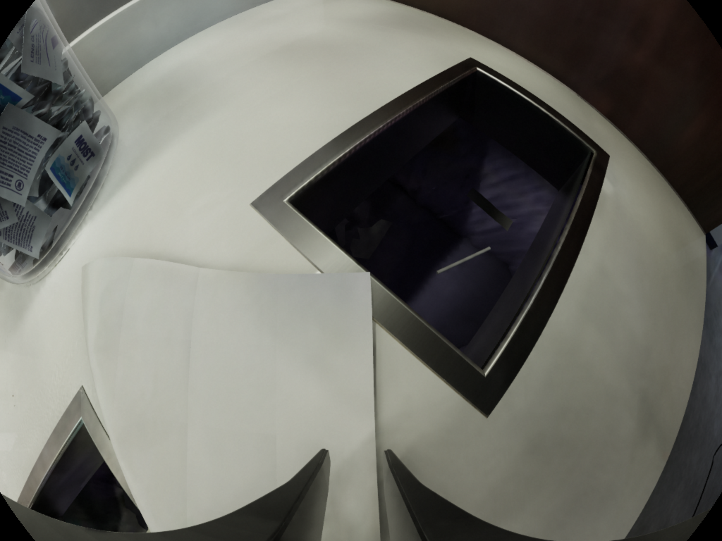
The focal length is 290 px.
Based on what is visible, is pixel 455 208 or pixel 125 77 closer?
pixel 125 77

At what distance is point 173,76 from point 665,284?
56.0cm

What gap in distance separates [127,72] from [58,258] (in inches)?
11.33

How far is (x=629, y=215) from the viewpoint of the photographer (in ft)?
0.609

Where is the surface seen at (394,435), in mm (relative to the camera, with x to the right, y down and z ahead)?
(17, 83, 130)

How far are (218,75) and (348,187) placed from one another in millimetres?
196

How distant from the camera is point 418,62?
9.46 inches

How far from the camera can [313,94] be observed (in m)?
0.214

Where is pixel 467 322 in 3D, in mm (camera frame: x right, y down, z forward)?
(201, 99, 523)

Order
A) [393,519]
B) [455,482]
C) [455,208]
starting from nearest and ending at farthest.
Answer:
[393,519], [455,482], [455,208]

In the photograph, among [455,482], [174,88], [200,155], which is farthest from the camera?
[174,88]

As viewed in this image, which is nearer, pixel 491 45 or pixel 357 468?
pixel 357 468

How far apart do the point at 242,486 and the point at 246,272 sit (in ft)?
0.384

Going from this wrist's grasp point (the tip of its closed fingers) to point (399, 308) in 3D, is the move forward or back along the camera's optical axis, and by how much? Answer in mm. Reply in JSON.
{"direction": "forward", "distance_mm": 51}

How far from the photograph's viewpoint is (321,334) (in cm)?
14.5

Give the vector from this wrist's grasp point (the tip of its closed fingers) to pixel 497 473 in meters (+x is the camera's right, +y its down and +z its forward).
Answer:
(0.077, 0.038, 0.020)

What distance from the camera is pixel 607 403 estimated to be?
0.432 ft

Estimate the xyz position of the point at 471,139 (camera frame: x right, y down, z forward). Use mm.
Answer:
(170, -201, 396)

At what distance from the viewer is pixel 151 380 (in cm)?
12.4

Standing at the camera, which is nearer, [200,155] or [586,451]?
[586,451]

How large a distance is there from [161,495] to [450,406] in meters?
0.163

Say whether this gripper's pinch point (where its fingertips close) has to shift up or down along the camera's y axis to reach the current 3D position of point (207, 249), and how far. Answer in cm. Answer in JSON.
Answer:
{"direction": "up", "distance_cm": 8.7}

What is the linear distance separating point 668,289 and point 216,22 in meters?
0.655

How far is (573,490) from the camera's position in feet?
0.367

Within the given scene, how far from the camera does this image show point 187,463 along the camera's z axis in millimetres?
110

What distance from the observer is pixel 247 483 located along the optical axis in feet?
0.360

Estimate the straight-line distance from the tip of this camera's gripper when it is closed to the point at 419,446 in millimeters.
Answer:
45
